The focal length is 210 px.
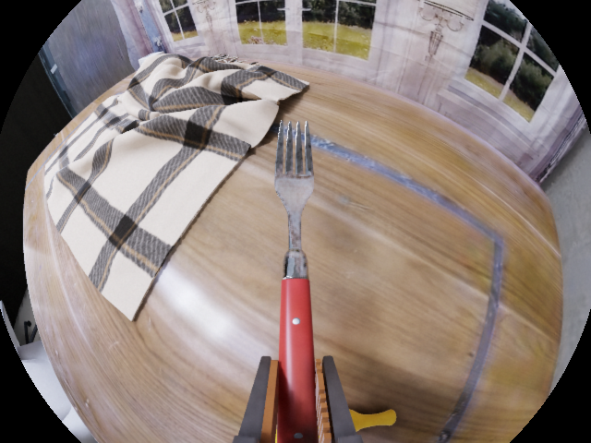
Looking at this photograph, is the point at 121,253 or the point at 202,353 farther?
the point at 121,253

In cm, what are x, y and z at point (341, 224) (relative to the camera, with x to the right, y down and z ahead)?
(4.4, 0.3, 19.9)

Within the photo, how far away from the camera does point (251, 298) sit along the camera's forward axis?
0.540 feet

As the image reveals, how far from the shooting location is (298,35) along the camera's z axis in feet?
1.14

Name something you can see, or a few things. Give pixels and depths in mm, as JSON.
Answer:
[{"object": "red-handled fork", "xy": [295, 417], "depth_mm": 56}, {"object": "yellow toy banana", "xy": [363, 420], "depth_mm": 98}]

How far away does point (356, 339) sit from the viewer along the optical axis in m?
0.15

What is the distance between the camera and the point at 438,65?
25.7 centimetres

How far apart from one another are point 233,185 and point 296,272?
6.27 inches

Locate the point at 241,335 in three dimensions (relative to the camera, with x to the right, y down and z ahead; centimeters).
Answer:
(-4.3, 9.1, 14.9)

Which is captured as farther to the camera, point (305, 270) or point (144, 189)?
point (144, 189)

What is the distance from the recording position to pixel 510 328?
0.428 ft

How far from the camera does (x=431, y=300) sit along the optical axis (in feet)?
0.52

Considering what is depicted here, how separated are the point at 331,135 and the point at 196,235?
0.21 m

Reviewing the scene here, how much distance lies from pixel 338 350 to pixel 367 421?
65 mm

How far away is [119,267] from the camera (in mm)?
164

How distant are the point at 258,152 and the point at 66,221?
33.2 cm

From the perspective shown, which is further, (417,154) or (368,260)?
(417,154)

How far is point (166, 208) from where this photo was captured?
20.4 centimetres
